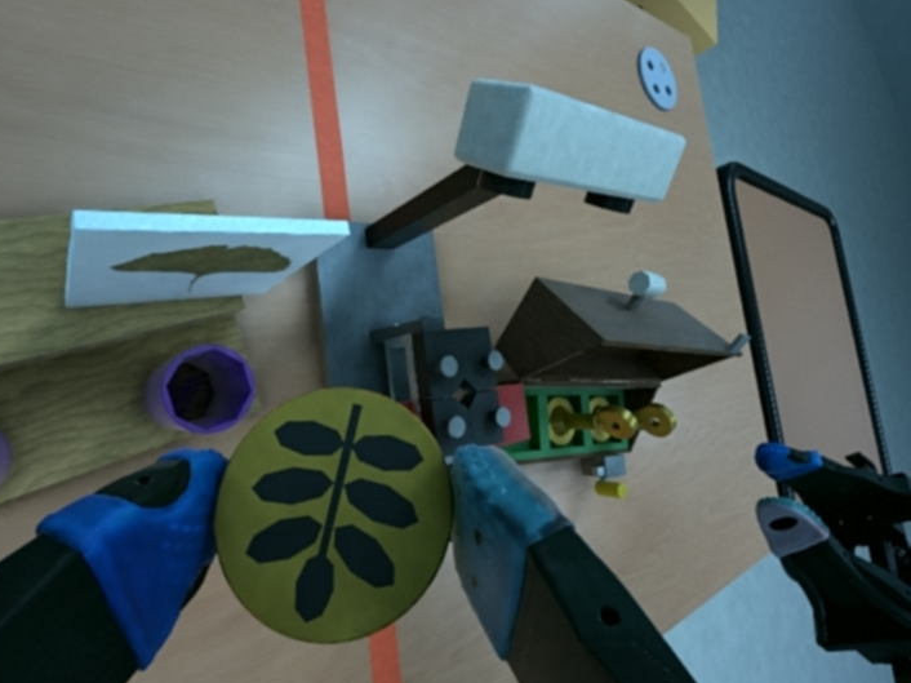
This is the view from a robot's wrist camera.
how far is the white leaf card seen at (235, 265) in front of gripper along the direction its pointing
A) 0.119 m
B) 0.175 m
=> A)
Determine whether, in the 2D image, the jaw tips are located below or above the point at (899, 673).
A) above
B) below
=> A)
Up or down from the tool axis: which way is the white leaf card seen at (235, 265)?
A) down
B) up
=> A)
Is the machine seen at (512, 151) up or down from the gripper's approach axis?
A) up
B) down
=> A)
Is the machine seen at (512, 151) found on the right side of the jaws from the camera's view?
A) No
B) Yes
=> B)
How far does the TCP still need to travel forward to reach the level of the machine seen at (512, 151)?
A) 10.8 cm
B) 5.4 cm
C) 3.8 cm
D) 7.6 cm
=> A)
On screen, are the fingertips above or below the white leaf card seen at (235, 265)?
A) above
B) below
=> B)
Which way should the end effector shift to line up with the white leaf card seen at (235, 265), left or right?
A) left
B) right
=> A)
